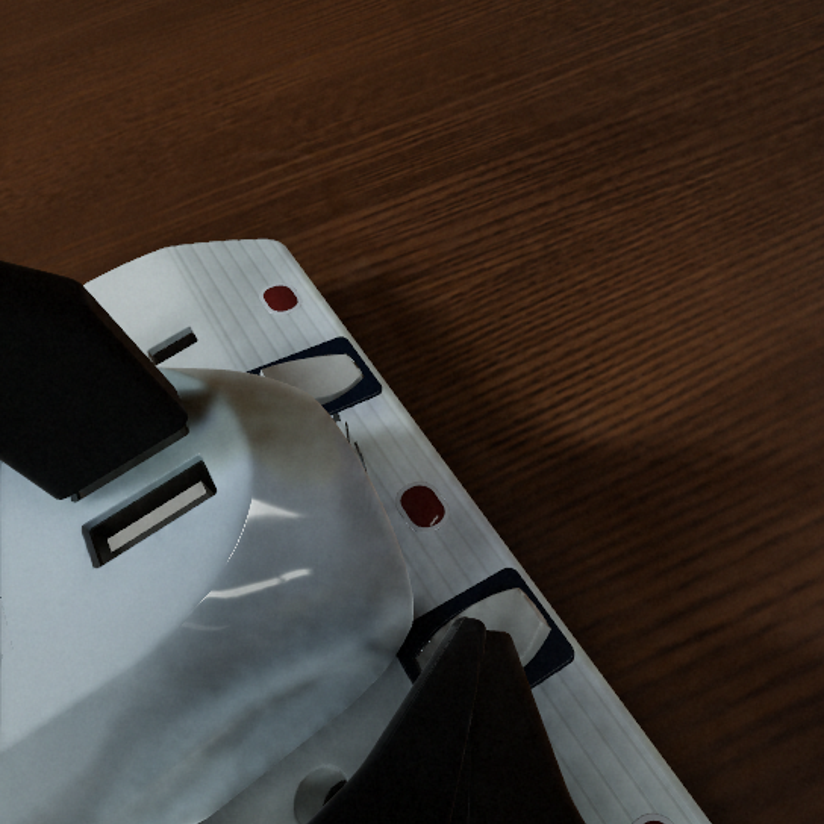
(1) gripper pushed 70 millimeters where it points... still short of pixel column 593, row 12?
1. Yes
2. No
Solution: 1
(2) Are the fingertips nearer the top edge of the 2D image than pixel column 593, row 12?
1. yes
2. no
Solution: 2
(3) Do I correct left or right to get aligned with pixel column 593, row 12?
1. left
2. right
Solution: 2
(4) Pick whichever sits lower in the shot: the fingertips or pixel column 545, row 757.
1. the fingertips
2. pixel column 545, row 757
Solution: 2
